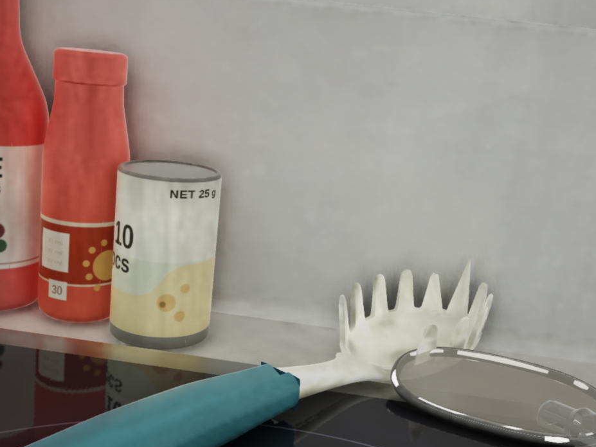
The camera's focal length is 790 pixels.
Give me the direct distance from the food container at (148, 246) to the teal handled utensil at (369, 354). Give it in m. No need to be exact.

0.07 m

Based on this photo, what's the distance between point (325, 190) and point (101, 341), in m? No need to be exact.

0.08 m

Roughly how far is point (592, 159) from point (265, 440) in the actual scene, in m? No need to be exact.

0.13 m

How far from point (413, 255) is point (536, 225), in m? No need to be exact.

0.04 m

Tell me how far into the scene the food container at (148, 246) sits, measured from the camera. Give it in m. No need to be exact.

0.21 m

